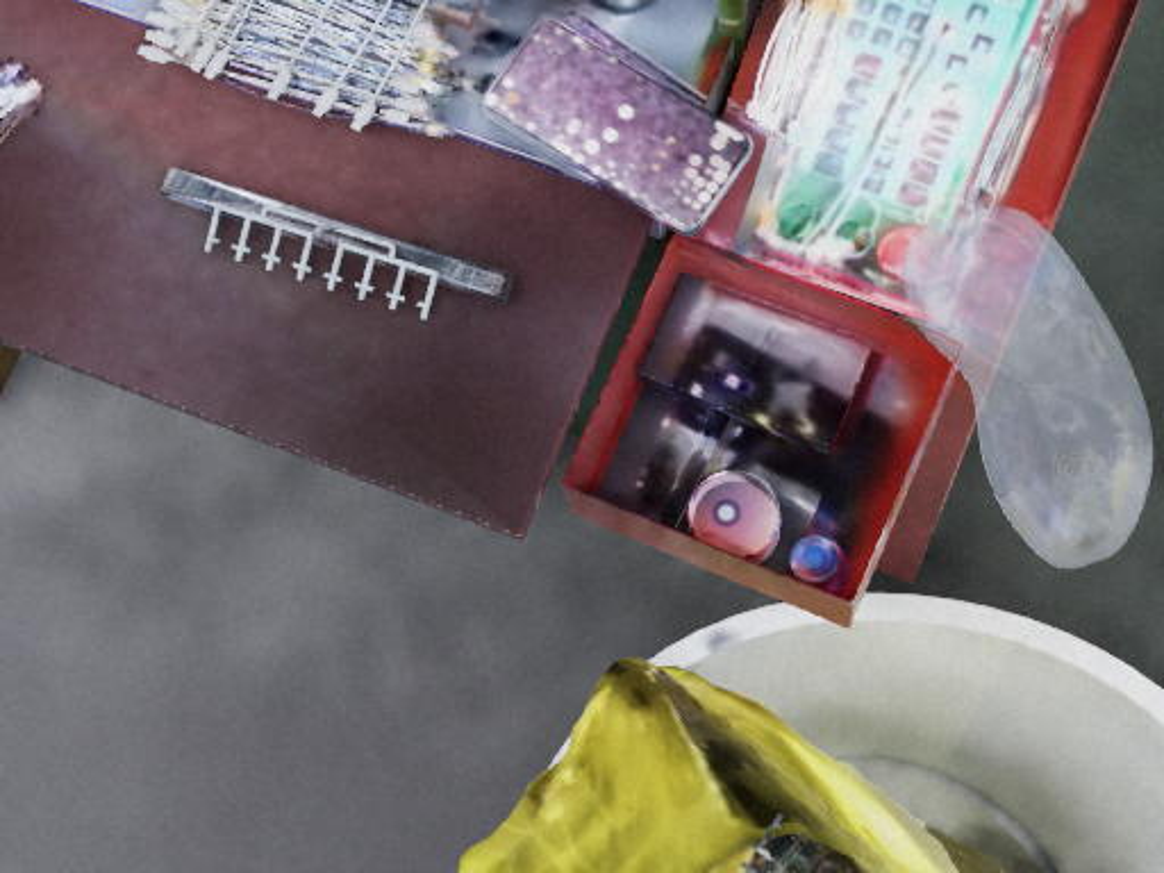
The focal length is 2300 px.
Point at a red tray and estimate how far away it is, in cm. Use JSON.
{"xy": [637, 419], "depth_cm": 155.4}
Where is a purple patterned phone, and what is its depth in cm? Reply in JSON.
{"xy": [692, 171], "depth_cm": 146.0}
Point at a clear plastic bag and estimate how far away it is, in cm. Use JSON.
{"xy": [1044, 378], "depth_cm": 143.2}
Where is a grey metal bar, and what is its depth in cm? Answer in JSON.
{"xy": [198, 187], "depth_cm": 147.9}
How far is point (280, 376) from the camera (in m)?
1.456
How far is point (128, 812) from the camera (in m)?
2.188
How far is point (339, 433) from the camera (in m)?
1.444
